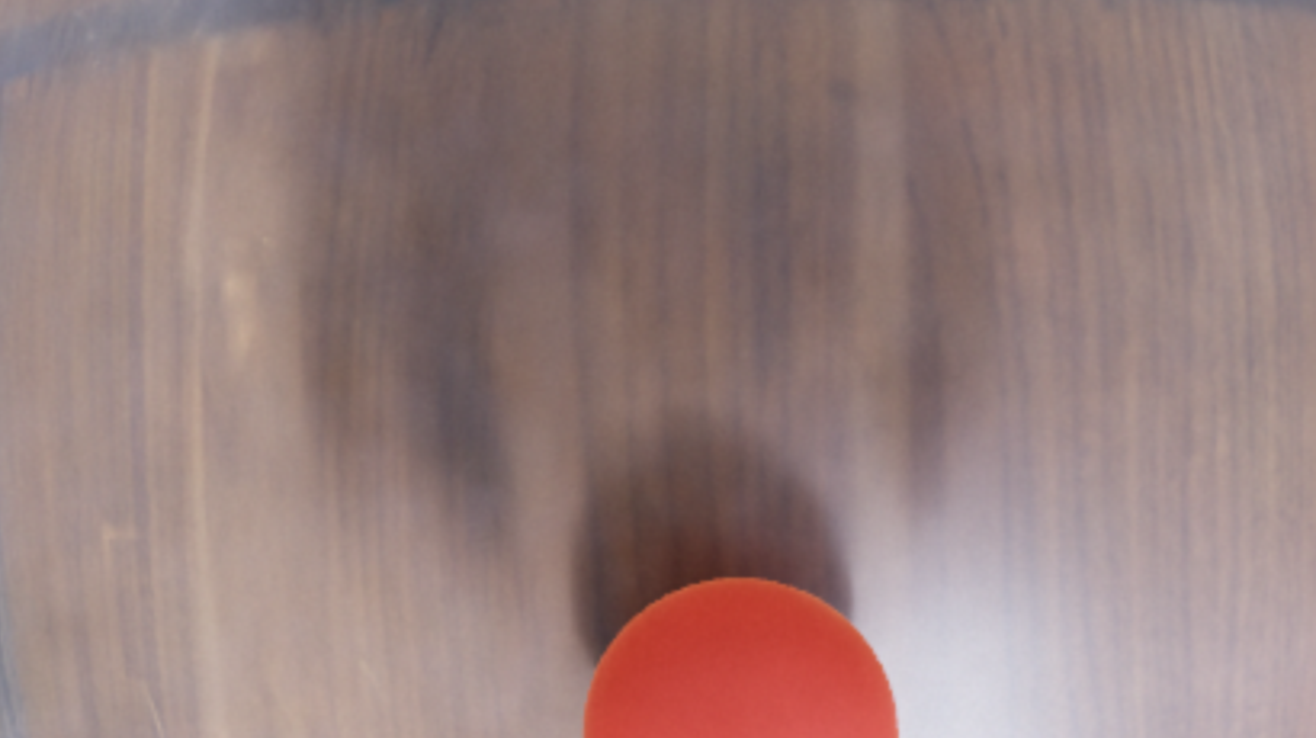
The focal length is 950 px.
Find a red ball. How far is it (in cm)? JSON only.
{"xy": [694, 717], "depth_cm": 15.3}
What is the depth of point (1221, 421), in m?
0.21
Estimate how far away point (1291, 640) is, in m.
0.22
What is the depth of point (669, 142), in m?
0.21
